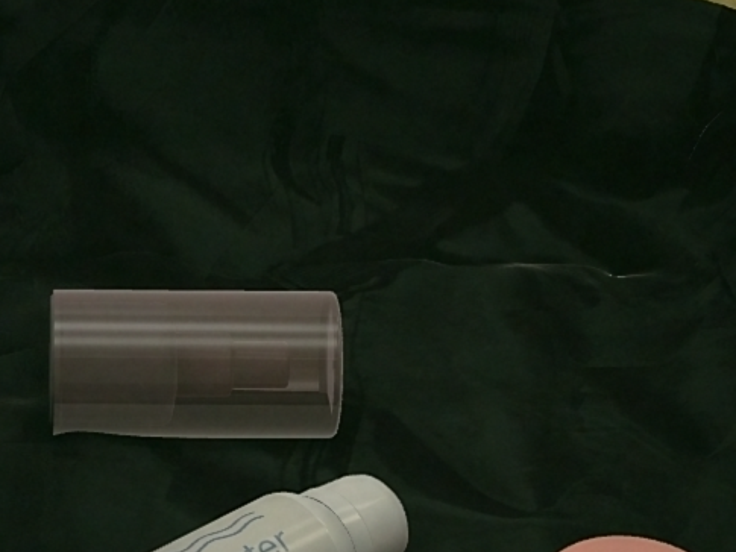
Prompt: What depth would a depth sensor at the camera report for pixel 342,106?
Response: From the viewpoint of this photo, pixel 342,106 is 105.7cm away.

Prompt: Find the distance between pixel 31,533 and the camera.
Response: Seen from the camera, pixel 31,533 lies at a depth of 87.1cm.

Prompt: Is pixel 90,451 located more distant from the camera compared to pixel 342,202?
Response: no

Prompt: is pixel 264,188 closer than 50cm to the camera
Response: no

